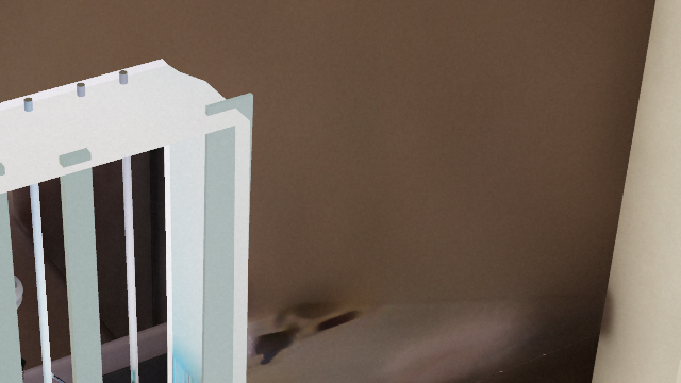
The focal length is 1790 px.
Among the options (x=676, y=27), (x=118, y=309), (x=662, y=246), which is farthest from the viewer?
(x=118, y=309)

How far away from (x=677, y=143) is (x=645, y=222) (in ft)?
0.82

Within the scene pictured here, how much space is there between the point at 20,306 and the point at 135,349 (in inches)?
88.12

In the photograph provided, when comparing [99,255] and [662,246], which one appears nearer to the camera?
[662,246]

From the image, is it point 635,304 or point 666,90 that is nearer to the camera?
point 666,90

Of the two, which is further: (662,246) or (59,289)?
(59,289)

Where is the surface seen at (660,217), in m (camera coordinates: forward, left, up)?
(3.885, -0.696, -0.057)

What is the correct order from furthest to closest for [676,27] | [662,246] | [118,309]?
[118,309], [662,246], [676,27]

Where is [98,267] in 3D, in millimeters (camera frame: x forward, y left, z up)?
(5320, 721, -227)

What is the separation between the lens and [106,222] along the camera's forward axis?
16.915 ft

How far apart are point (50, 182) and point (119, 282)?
0.47 metres

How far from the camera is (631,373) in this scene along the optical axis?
4.15m

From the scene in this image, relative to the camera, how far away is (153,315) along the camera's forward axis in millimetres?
5053

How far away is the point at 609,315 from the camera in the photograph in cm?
416.7

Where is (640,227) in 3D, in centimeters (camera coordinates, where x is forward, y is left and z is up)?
(396.1, -66.4, -7.9)

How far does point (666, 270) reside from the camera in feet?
12.86

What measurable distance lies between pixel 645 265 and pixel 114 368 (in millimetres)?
1240

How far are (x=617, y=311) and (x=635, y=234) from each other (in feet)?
0.77

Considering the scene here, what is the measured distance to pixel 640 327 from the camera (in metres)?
4.07

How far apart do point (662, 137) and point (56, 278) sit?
245.7cm

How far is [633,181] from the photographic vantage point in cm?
393.5

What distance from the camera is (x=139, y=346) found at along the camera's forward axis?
13.816 ft

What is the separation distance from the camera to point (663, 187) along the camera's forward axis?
3846 mm
